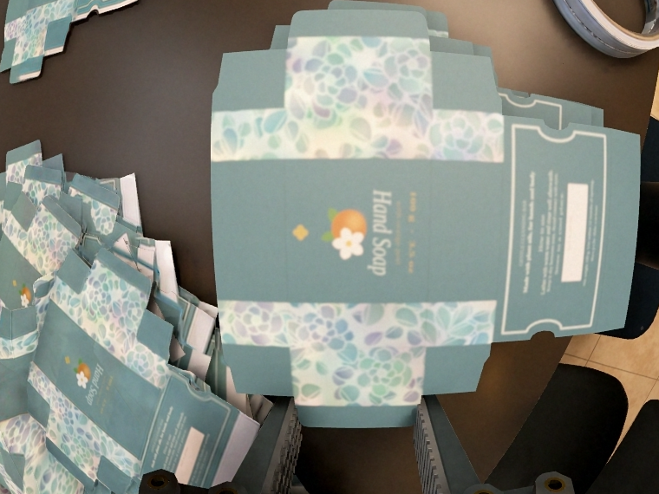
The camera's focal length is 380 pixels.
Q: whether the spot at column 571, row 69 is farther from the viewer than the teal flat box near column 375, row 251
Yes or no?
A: yes
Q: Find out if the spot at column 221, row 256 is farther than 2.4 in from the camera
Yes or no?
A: yes
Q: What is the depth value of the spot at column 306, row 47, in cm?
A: The camera is 11 cm from the spot at column 306, row 47.
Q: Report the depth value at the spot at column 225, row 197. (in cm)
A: 12 cm, roughly.
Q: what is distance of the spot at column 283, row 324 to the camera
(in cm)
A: Close to 13 cm.
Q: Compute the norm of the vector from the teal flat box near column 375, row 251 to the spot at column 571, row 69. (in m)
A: It's about 0.17 m.
